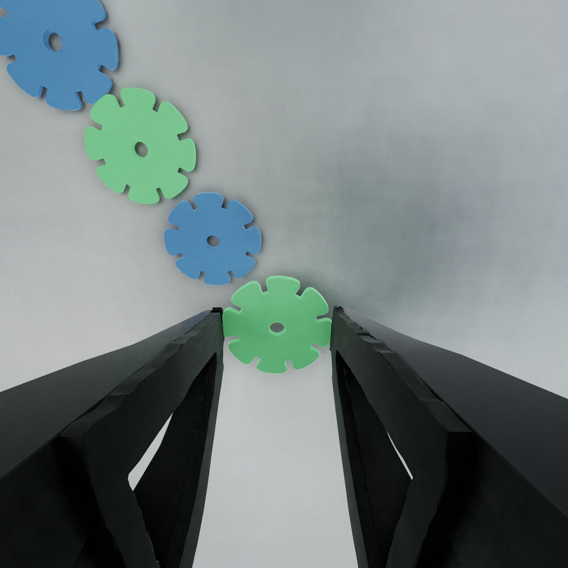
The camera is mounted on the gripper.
Q1. Please determine how far apart the green snowflake block at pixel (251,342) and the blue snowflake block at pixel (32,16) are. In cm, please. Roughly is fine. Spell it out.
A1. Eleven centimetres

Q2. quick q: the blue snowflake block at pixel (32,16) under 17 centimetres from the cam? Reply YES or NO.
A2. YES

Q3. Depth of the green snowflake block at pixel (251,342) from the viewer? In cm, please. Roughly is fine. Spell it out.
A3. Ten centimetres

Q4. Please tell me whether the spot at (313,213) or the spot at (260,35) is farther from the camera.
A4. The spot at (313,213)

Q5. Could you tell me how far apart the spot at (546,283) and the spot at (223,201) really are? In cm, please. Roughly is fine. Spell it out.
A5. Twelve centimetres

